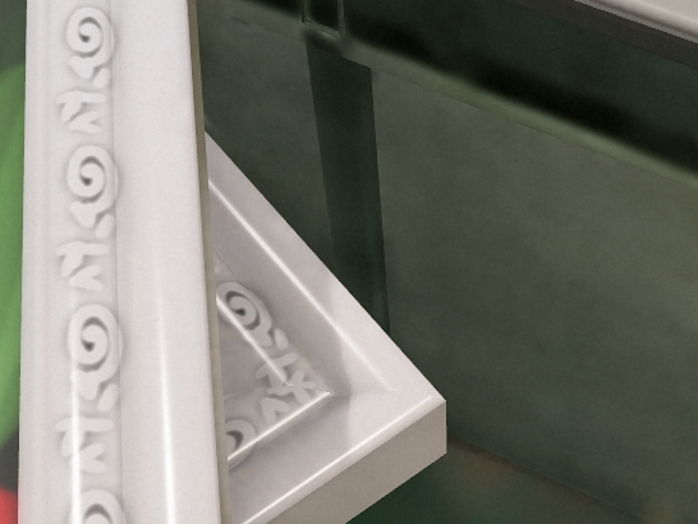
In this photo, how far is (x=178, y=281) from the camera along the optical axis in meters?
0.21

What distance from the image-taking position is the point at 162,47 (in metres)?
0.24

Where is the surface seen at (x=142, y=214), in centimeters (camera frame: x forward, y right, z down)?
(21.7, -3.2, -0.7)

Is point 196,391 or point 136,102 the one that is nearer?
point 196,391

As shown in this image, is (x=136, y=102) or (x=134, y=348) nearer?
(x=134, y=348)

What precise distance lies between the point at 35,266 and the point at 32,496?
0.131ft

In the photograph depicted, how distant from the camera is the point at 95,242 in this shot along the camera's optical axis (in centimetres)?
21.7

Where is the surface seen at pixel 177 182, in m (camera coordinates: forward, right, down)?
(0.220, -0.027, -0.012)

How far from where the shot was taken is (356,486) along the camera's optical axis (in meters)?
0.24

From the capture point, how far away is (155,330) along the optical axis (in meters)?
0.20

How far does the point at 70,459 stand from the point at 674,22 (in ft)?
0.58

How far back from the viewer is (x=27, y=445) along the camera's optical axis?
20.3 cm

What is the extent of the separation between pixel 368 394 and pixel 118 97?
65 mm

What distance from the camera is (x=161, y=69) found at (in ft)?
0.77

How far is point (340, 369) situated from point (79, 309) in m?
0.05

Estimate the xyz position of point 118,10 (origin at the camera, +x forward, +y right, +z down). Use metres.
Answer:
(0.246, -0.040, -0.044)

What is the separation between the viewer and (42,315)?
213mm

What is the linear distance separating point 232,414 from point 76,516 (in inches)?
2.07

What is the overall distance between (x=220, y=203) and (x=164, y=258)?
0.172 feet

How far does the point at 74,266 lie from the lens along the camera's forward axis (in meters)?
0.21
